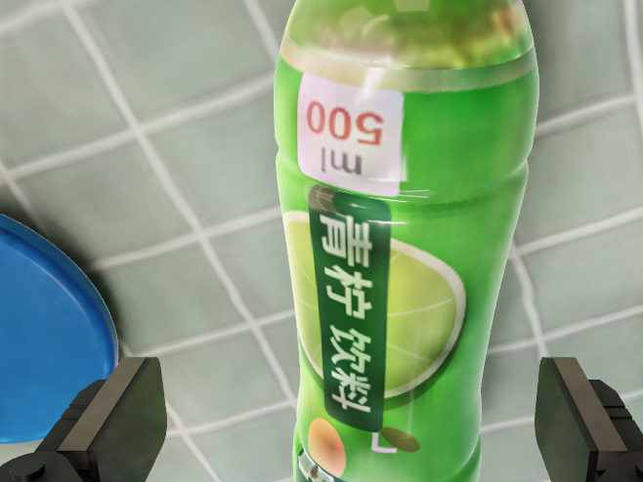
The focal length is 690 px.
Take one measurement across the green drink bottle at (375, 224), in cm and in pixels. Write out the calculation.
Actual size ≈ 5.7 cm
Endpoints: (283, 224), (515, 224)
Apparent size = 515 - 283 = 232 px
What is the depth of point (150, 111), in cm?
20.4
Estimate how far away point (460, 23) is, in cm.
13.8
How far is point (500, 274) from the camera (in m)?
0.183
